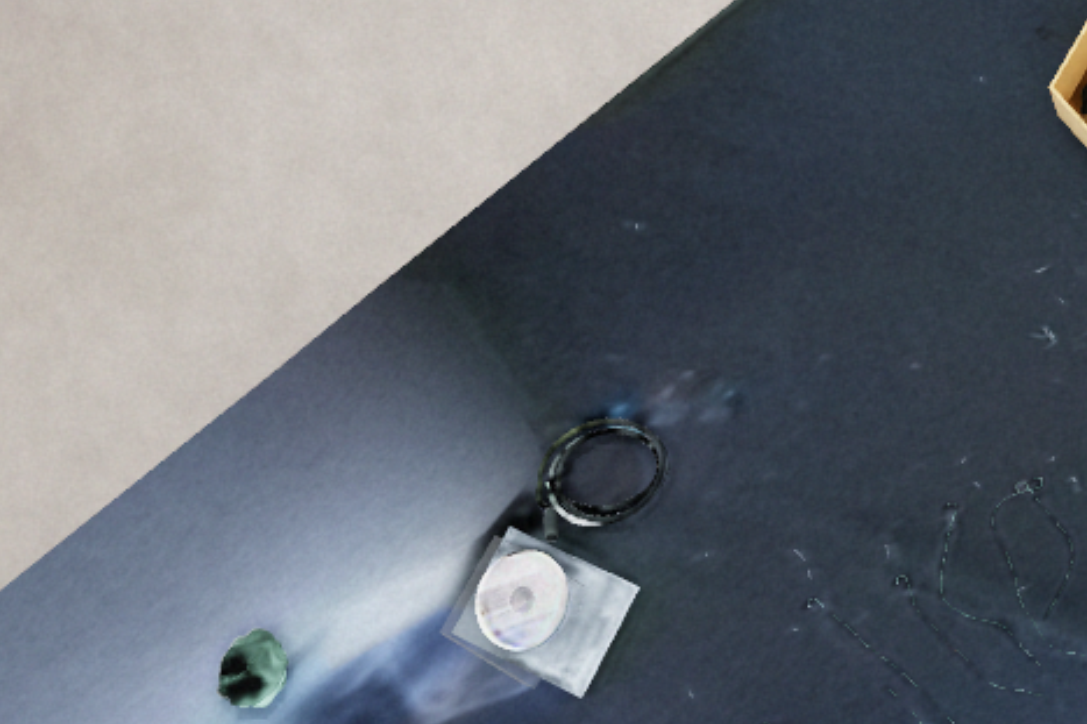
To fit around the clear square tag at 510,587, the fingers should spread 0.11 m.
The distance between the lens and the clear square tag at 510,587 is 1.33 m.
